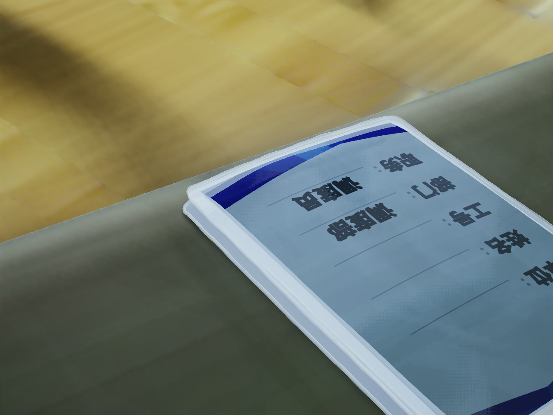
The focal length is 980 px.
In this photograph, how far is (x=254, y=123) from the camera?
324mm

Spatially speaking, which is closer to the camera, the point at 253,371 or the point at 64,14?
the point at 253,371

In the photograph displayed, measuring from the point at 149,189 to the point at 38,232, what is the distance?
5.6cm

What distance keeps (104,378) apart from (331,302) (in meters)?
0.053

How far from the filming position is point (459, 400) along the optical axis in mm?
200

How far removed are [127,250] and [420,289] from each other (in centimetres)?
7.1

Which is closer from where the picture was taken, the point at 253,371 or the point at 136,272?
the point at 253,371

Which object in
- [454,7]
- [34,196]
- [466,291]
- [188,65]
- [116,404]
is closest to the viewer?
[116,404]

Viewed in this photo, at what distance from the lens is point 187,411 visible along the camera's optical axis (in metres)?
0.200

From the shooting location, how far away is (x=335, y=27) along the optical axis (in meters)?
0.384

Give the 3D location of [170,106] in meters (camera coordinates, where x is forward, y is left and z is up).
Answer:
(0.327, 0.035, 0.034)

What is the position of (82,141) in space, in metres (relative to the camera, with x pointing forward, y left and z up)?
(0.306, 0.061, 0.021)

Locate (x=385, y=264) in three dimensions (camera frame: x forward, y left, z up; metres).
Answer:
(0.230, -0.026, -0.013)

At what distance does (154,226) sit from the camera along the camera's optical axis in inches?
9.69

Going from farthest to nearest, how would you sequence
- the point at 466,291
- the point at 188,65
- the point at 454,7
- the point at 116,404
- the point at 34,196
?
the point at 454,7 → the point at 188,65 → the point at 34,196 → the point at 466,291 → the point at 116,404

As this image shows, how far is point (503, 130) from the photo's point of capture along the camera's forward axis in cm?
30.0

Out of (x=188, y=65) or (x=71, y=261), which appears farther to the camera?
(x=188, y=65)

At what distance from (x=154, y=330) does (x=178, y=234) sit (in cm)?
3.4

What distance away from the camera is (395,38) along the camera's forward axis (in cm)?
38.2

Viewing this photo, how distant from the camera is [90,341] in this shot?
0.213 meters

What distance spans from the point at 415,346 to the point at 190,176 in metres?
0.111

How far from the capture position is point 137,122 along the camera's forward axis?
31.7 cm

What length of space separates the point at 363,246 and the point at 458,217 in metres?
0.029
